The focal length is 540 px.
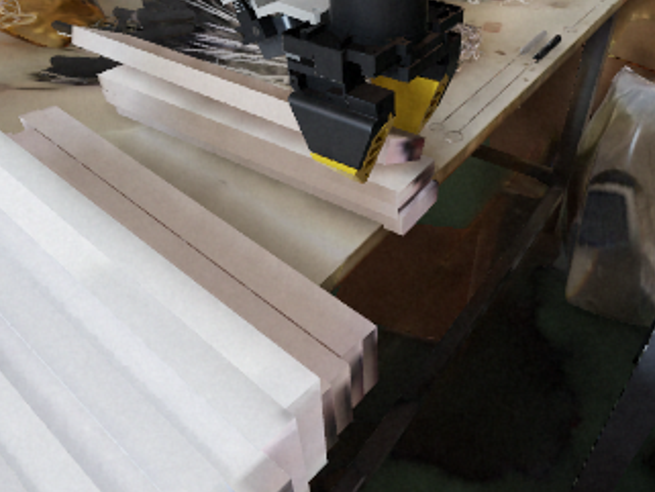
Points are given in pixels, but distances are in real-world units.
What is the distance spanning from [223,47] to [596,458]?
25.05 inches

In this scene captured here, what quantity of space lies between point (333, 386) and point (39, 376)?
0.367ft

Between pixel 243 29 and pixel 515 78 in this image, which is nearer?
pixel 243 29

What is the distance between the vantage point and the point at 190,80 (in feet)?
1.418

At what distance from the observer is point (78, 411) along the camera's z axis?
182 mm

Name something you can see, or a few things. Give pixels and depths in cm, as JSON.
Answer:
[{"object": "long rectangular box", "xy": [225, 80], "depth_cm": 41.2}]

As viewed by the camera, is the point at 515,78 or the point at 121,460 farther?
the point at 515,78

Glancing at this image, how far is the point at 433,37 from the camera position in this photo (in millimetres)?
314

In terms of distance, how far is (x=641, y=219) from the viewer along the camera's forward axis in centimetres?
96.6

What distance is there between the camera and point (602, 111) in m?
1.010

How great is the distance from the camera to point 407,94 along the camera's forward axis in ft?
1.211

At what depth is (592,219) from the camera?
1027 mm

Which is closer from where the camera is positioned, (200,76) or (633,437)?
(200,76)

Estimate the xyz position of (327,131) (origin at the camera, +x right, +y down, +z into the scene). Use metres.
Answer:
(0.003, -0.067, 0.323)

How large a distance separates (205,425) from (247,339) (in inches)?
1.30

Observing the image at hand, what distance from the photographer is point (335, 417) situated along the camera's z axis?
260mm

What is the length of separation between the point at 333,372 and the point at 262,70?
410mm

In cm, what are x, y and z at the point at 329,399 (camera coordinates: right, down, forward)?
(0.3, 6.9, 24.6)
